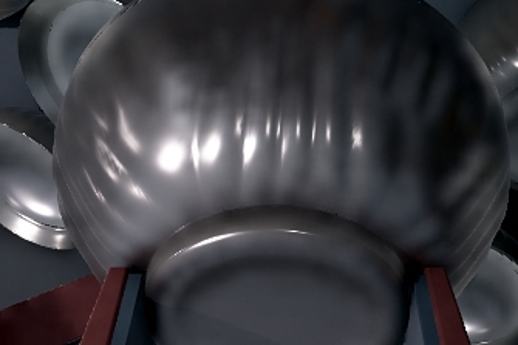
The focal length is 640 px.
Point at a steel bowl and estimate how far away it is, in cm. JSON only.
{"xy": [251, 184], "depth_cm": 12.1}
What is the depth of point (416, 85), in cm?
12.6
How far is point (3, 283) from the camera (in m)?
0.464
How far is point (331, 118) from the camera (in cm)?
11.9
